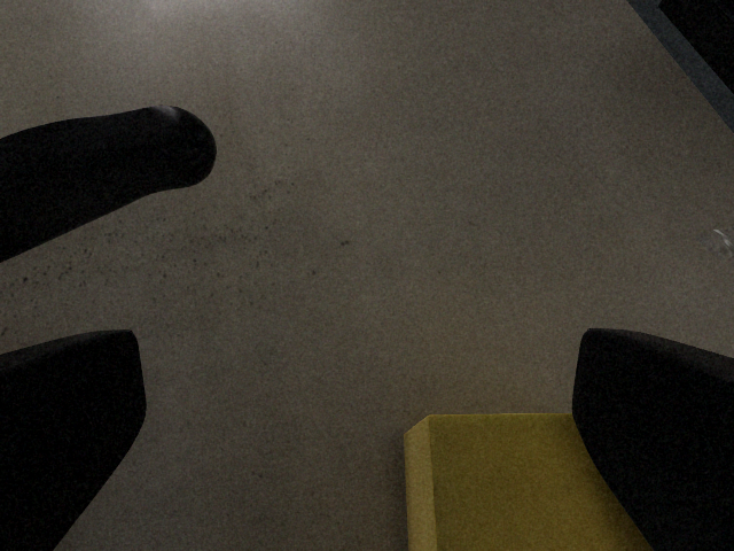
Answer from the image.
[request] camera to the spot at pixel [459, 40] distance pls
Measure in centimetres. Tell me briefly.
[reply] Looks like 23.2 centimeters.
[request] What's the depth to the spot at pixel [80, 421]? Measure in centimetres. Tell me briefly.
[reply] It's roughly 7.1 centimeters from the lens.
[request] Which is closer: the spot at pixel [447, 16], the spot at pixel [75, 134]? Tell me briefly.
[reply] The spot at pixel [75, 134] is closer to the camera.
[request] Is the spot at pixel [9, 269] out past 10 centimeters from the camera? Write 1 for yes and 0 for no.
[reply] 1
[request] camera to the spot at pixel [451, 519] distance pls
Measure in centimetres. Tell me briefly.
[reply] I'd estimate 8.8 centimeters.
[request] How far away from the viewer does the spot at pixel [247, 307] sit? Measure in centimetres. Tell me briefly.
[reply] It's 16.8 centimeters away.
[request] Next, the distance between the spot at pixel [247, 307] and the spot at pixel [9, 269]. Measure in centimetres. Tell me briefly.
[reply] Somewhere around 9.7 centimeters.
